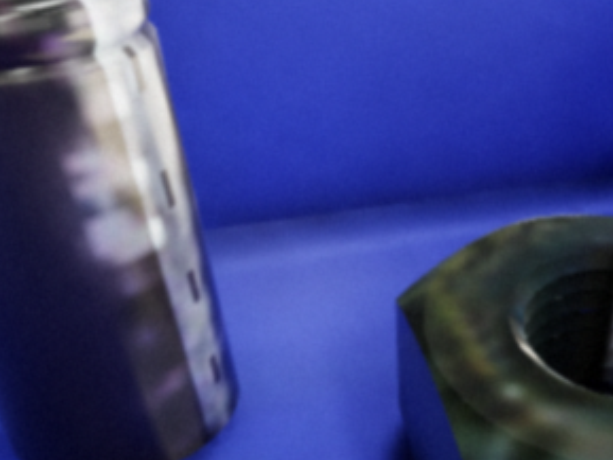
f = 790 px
Which is the more distant of the dark capacitor located at (x=32, y=109) and point (x=459, y=109)? point (x=459, y=109)
Say the depth of point (x=60, y=382). 0.086 m
What's the as-the-crow-flies distance from the dark capacitor located at (x=32, y=109) to point (x=459, y=109)? 0.087 m
the camera and point (x=609, y=60) more than 0.3 m apart? Write 1 for yes and 0 for no. 0
Which object lies further away from the lens, point (x=503, y=230) or point (x=429, y=143)? point (x=429, y=143)
Let me know the depth of point (x=340, y=244). 0.137 m
How far away from the viewer does point (x=342, y=395) sit? 0.104 m
what's the real distance point (x=340, y=244) to point (x=60, y=382) 0.061 m
